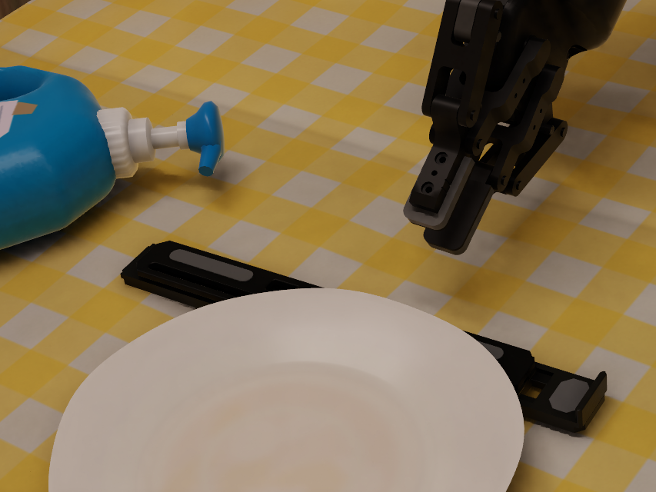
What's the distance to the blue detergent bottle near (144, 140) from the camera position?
83.9 cm
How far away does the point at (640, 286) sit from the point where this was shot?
74.6 cm
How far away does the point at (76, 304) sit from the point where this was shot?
79.2 cm
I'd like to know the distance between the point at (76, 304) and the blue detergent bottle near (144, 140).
10.6 cm
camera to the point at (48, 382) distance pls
74.6 cm
